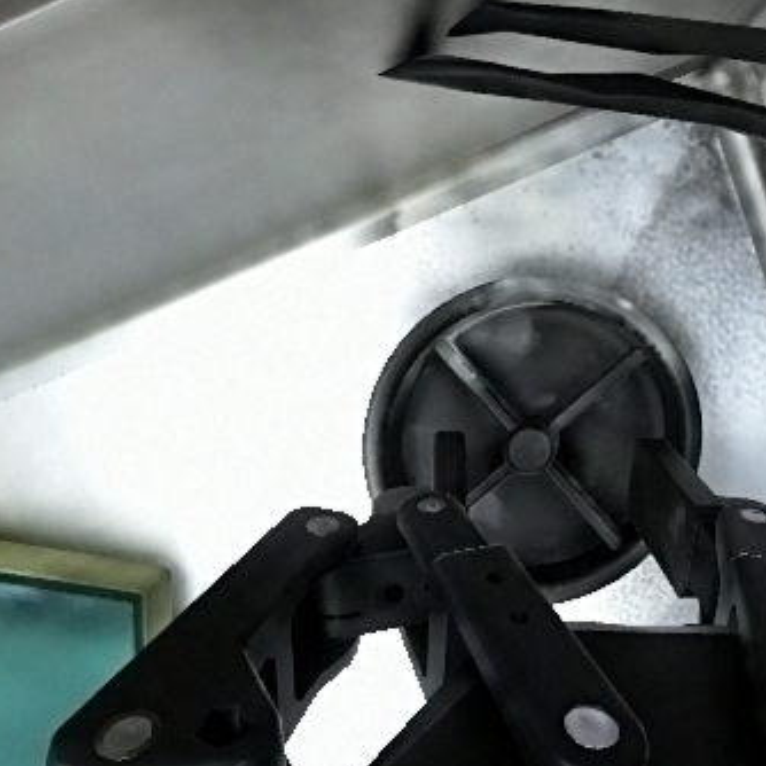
Q1. What's the horizontal offset of the point at 569,170 from the tool tip in this view? A rough figure will do.
A1. 1 cm to the right

Q2. pointing at the point at 679,402: required horizontal and vertical move
A rough figure will do.
A2. 3 cm to the right, 1 cm up

Q3. Looking at this frame, should the TCP go left to align with the point at 411,368? Yes or no?
A3. yes

Q4. How far forward of the tool tip is the point at 569,170, along the tool axis? A rough figure will do.
A4. 4 cm

Q5. Does the hand have to go higher or lower in its camera image to point at the point at 569,170?
A5. up

Q6. How far away from the viewer does the point at 411,368 sit? A rough figure will do.
A6. 17 cm

